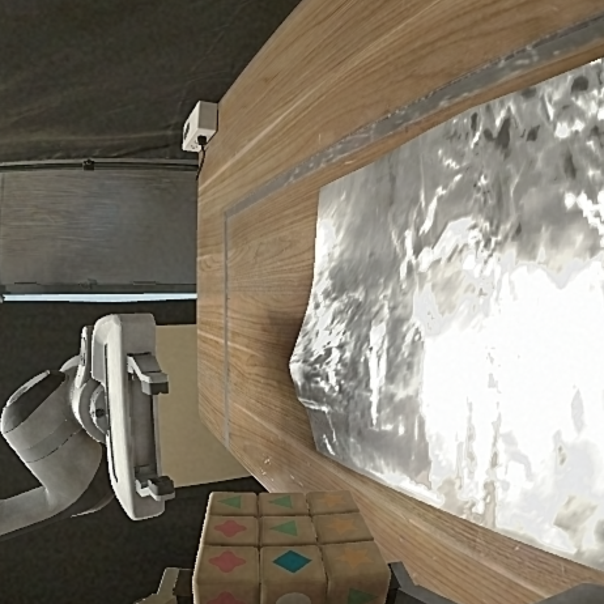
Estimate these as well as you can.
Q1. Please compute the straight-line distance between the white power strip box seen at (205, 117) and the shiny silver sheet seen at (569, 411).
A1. about 81.6 centimetres

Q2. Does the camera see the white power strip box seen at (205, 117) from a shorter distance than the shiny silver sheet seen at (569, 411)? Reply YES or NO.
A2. NO

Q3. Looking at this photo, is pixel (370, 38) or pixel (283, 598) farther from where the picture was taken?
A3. pixel (370, 38)

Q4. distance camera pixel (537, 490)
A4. about 21.1 centimetres

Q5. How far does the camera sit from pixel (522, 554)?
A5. about 21.2 centimetres

